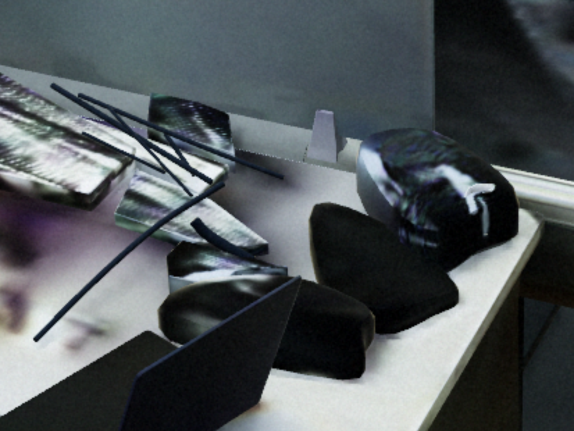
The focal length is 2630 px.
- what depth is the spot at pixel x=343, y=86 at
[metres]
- 4.06 meters.
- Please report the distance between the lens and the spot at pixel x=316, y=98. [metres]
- 4.09 meters.
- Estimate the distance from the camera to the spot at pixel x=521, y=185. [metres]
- 4.03 meters.
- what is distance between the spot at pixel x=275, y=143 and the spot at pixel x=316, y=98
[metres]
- 0.11 meters.
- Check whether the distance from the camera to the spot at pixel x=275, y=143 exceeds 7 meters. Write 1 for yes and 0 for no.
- 0
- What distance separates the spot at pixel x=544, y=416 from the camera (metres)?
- 4.83 meters.
